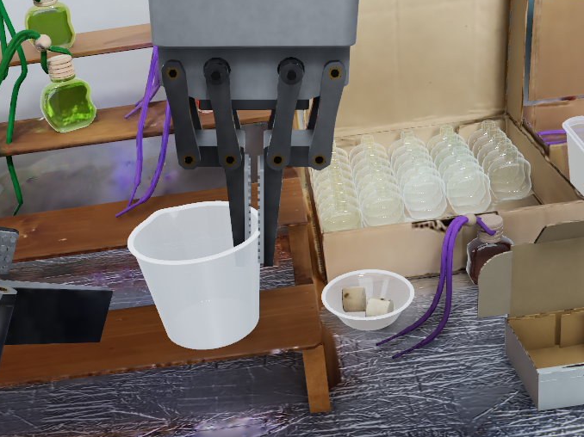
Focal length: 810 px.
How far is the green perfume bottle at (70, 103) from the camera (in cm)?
59.9
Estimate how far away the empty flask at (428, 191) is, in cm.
73.3
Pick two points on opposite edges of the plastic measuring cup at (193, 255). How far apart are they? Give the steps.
Real size ~ 8.3 cm
Opposite edges: (193, 203), (193, 349)
Size in pixels = 349 - 203 = 146 px
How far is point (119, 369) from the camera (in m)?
0.508
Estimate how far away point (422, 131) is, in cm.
83.2
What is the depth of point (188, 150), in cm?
39.2
